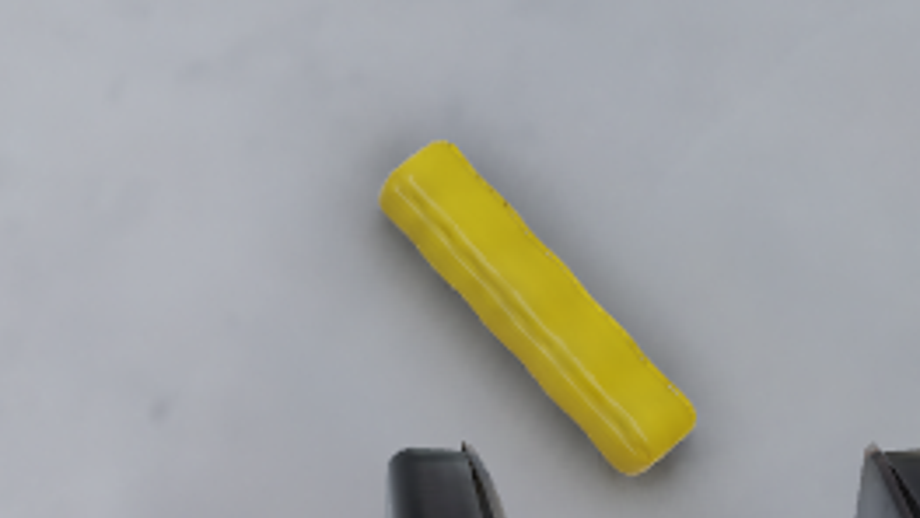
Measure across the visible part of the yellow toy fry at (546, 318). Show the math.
Physical size ≈ 5.3 cm
Endpoints: (402, 161), (667, 451)
Size in pixels = √((667 - 402)² + (451 - 161)²) = 393 px
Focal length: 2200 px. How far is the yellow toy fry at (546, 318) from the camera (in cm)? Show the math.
Distance = focal length · physical size / size in pixels = 2200 · 5.3 / 393 = 29.7 cm
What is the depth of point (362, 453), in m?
0.296
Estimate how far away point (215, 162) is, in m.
0.305
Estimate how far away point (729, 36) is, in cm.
32.7
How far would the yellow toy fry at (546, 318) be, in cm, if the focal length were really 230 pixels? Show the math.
Distance = focal length · physical size / size in pixels = 230 · 5.3 / 393 = 3.1 cm
